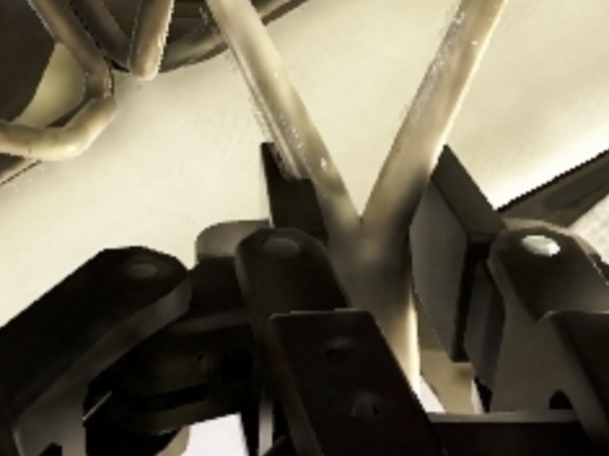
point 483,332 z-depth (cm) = 13
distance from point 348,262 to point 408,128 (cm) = 2
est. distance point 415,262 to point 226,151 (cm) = 10
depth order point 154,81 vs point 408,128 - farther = point 154,81
